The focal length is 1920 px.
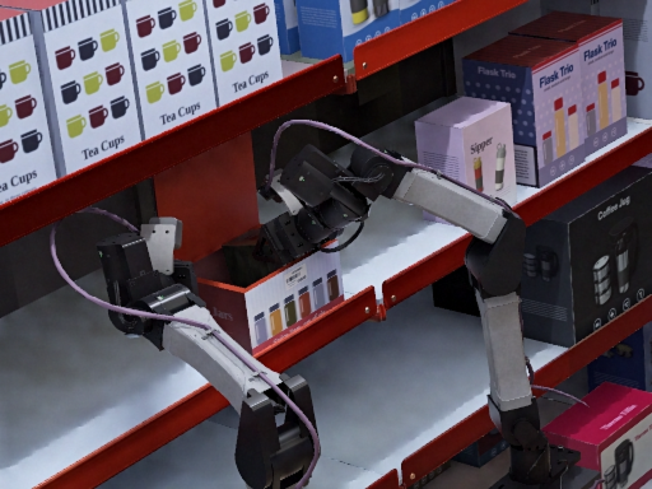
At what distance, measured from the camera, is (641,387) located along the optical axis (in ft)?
12.846

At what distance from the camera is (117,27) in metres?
2.531

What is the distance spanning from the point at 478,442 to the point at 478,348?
305 millimetres

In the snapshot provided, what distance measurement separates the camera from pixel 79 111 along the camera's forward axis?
250.2cm

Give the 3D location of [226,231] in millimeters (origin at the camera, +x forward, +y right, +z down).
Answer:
(2997, -156, -21)

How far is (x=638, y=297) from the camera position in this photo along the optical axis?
365.4cm

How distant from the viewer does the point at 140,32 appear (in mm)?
2564

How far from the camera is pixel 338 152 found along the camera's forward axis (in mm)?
3684

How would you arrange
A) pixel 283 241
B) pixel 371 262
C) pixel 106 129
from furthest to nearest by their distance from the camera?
pixel 371 262 → pixel 283 241 → pixel 106 129

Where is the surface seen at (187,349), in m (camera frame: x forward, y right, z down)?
(2.478, -0.178, 0.135)

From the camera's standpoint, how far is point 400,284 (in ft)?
10.025

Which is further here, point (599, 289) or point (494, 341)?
point (599, 289)

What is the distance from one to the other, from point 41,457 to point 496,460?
1.409m

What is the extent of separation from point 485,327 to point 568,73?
66.8cm

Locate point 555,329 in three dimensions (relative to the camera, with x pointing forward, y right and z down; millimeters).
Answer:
(3525, 421, 155)

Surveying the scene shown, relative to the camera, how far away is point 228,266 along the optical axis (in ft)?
9.742

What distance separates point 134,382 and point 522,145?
36.04 inches

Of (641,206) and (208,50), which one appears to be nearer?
(208,50)

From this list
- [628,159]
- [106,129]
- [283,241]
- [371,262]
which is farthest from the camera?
[628,159]

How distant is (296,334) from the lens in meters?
2.875

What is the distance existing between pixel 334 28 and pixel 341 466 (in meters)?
0.756

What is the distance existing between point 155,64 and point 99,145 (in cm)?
14.3

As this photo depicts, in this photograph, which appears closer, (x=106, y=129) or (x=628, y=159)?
(x=106, y=129)
